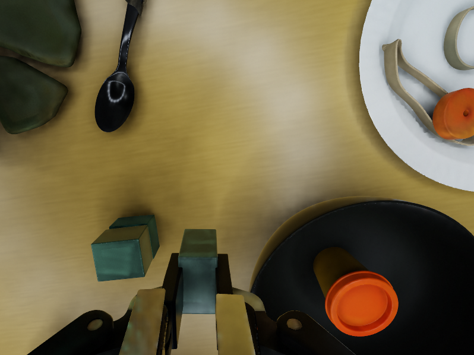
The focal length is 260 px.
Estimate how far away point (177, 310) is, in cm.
10.8
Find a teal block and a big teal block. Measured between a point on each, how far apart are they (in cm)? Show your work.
Teal block: at (199, 259), depth ≈ 12.5 cm
Big teal block: at (110, 262), depth ≈ 19.9 cm
Difference in the image plane ≈ 7.8 cm
Depth difference = 19.9 − 12.5 = 7.4 cm
Distance = √(difference in the image plane² + depth difference²) = √(7.8² + 7.4²) = 10.8 cm
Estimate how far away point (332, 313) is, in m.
0.191
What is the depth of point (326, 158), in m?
0.234
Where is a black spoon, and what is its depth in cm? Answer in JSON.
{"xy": [122, 88], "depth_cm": 22.9}
